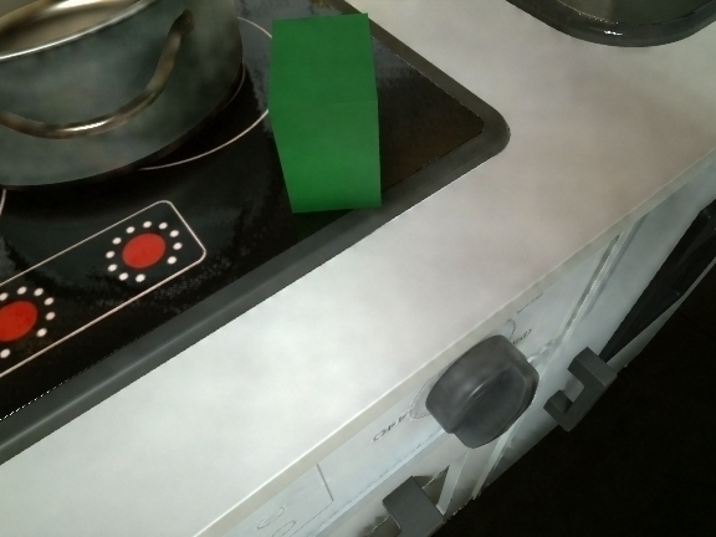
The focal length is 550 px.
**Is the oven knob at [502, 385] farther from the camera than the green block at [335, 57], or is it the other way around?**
the oven knob

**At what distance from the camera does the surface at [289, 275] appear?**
15.3cm

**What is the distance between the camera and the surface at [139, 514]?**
12.2cm

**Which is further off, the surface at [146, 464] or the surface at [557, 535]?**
the surface at [557, 535]

